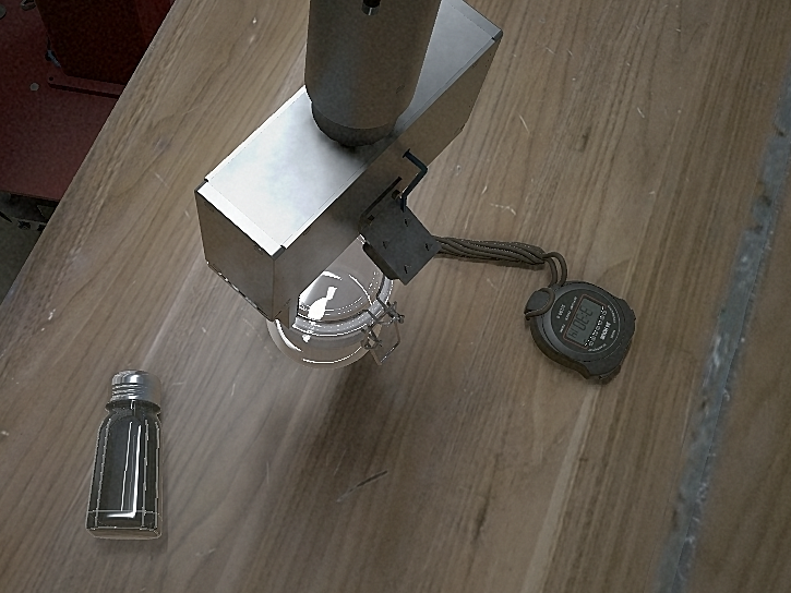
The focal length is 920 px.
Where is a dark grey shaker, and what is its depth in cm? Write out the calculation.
Pixel: (124, 471)
Edge pixels: (123, 399), (123, 539)
Size in pixels = 539 - 399 = 140 px
Real size ≈ 8.6 cm
Distance from the camera = focal length × real size / size in pixels = 920 × 8.6 / 140 = 56.5 cm
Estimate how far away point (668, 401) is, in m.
0.615
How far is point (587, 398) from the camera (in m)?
0.615
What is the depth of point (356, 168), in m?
0.369
